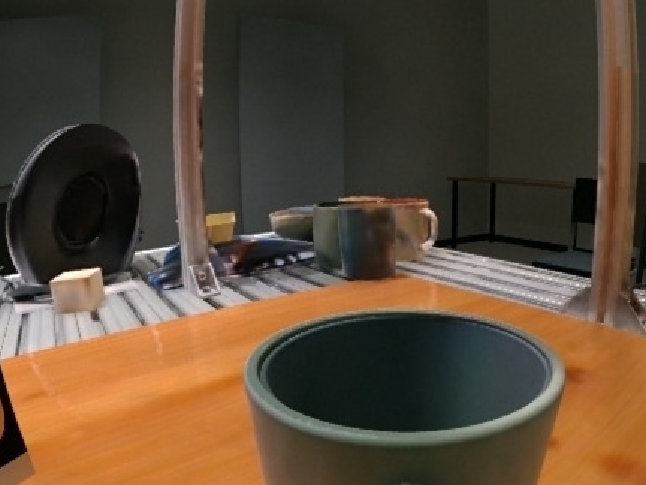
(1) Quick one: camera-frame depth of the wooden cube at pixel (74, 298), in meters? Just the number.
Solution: 0.524
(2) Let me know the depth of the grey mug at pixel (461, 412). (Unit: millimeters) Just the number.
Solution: 148
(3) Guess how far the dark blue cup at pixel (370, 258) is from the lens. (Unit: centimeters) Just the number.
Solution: 58.8
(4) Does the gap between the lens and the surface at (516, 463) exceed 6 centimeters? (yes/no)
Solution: yes
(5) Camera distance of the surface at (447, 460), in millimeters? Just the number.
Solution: 79
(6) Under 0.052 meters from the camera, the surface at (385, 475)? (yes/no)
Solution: no
